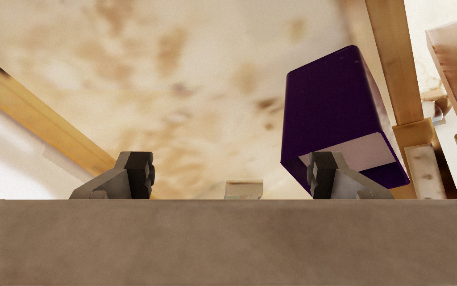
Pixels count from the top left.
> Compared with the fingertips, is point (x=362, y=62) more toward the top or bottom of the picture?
Point (x=362, y=62) is closer to the top edge than the fingertips.
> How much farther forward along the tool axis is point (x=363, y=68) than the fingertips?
About 11.5 cm along the axis.
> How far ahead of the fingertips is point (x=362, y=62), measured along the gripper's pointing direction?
Point (x=362, y=62) is 12.4 cm ahead.
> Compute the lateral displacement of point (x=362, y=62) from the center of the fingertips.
Something like 10.4 cm to the right.
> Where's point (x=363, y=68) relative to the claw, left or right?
It's right for point (x=363, y=68).
